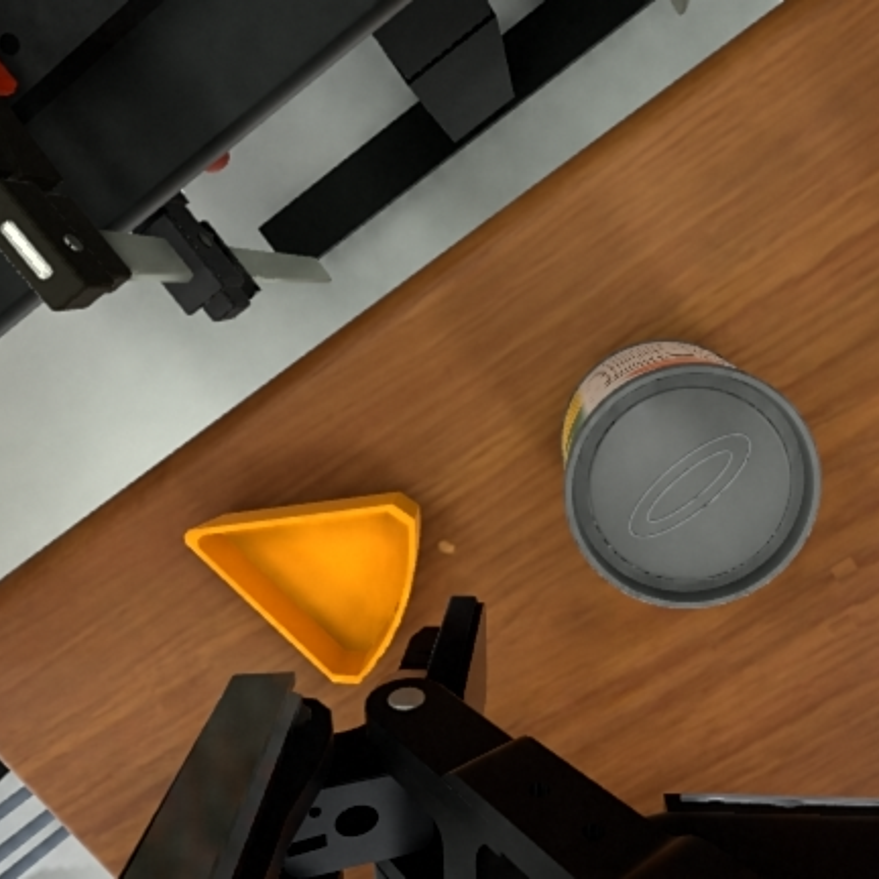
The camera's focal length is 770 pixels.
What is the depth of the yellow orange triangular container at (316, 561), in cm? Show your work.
Physical size ≈ 5.3 cm
Opposite edges: (264, 617), (379, 494)
Apparent size = √((379 − 264)² + (617 − 494)²) = 168 px
Distance from the camera = focal length × physical size ÷ apparent size = 770 × 5.3 ÷ 168 = 24.3 cm
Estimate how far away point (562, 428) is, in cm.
24.4
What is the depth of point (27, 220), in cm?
20.7
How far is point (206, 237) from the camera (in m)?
0.316
